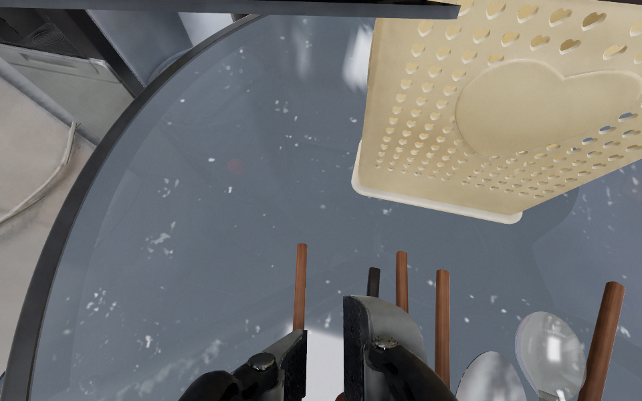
Of the black chopstick at (x=370, y=285) and point (x=428, y=42), which one is farther from the camera? the black chopstick at (x=370, y=285)
Okay, point (x=19, y=132) versus point (x=611, y=346): which one's closer to the camera? point (x=611, y=346)
Between point (x=492, y=72) and the clear grey plastic spoon at (x=546, y=345), which is at greater depth? the clear grey plastic spoon at (x=546, y=345)
What's the camera's distance to point (x=302, y=315) in mm? ~144 millimetres
